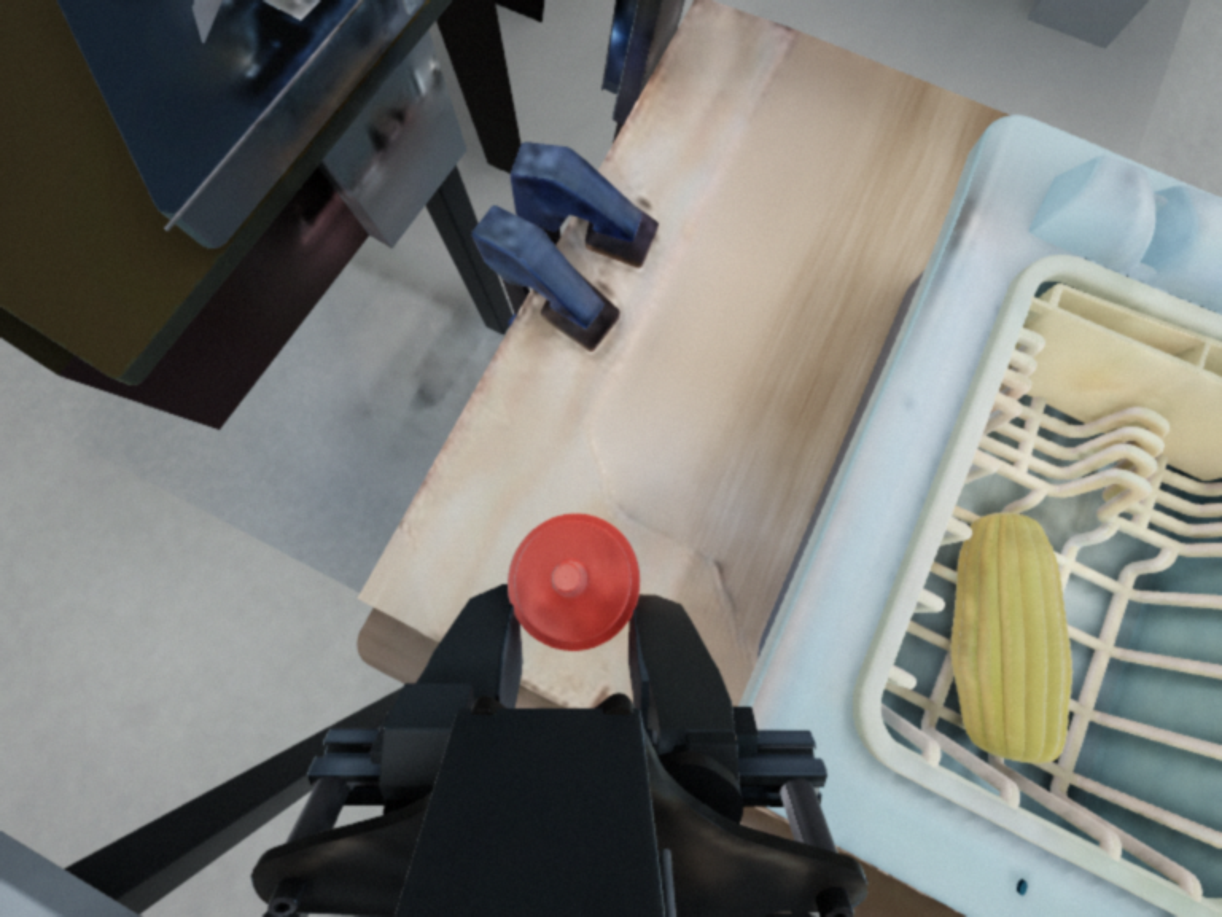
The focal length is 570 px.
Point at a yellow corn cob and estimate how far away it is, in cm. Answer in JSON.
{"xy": [1017, 640], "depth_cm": 19.2}
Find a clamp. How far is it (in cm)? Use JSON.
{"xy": [616, 225], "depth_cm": 28.0}
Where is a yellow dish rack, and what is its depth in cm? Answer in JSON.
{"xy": [1167, 397], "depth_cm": 20.3}
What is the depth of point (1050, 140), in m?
0.215
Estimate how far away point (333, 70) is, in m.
0.401
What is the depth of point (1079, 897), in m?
0.165
